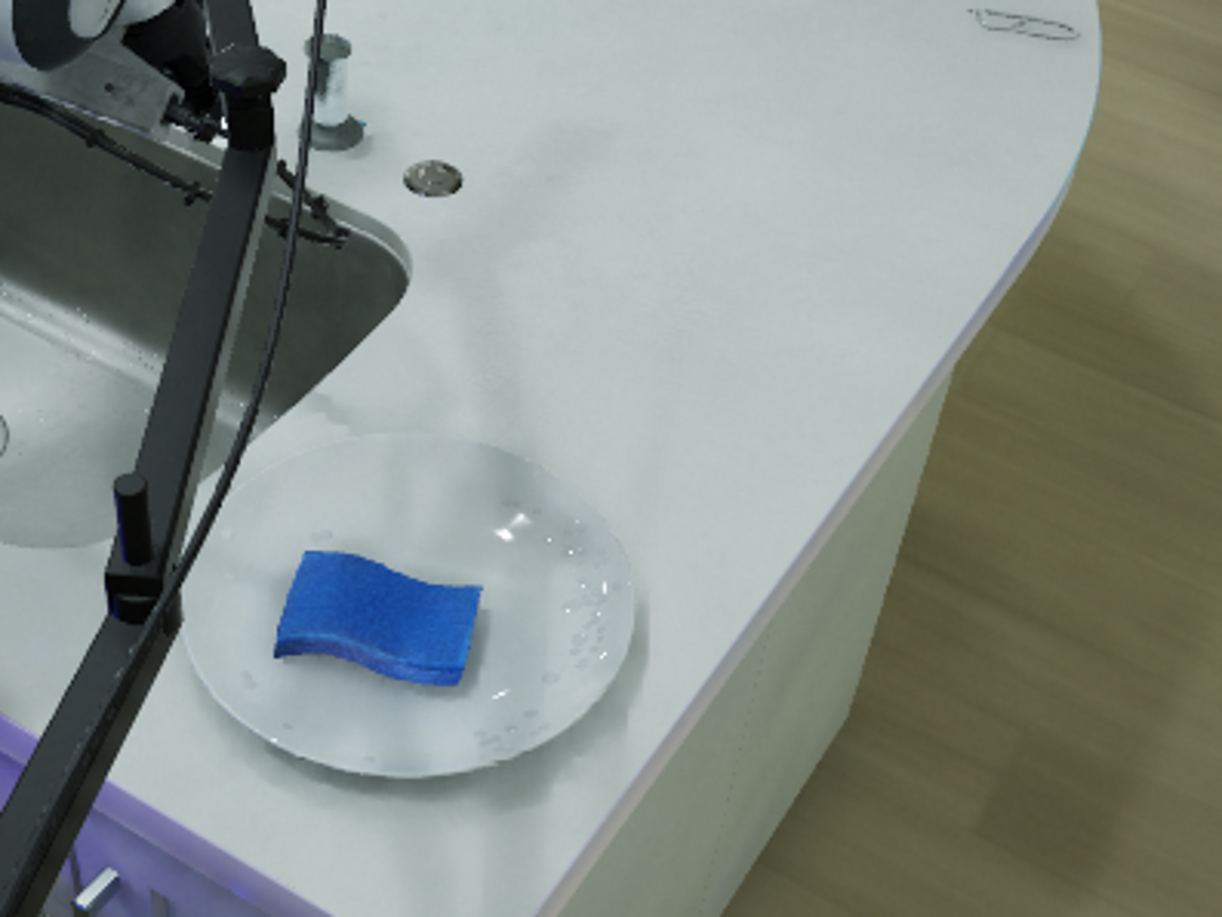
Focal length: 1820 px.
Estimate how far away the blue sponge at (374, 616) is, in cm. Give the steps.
True size ~ 11.0 cm
Opposite edges: (286, 600), (470, 634)
Size in the image = sqrt((470 - 286)**2 + (634 - 600)**2) = 187 px
Depth = focal length * true size / size in the image = 1820 * 11.0 / 187 = 107.1 cm
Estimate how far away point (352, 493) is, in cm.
115.5
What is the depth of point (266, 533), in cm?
112.1
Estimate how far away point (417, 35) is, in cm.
157.4
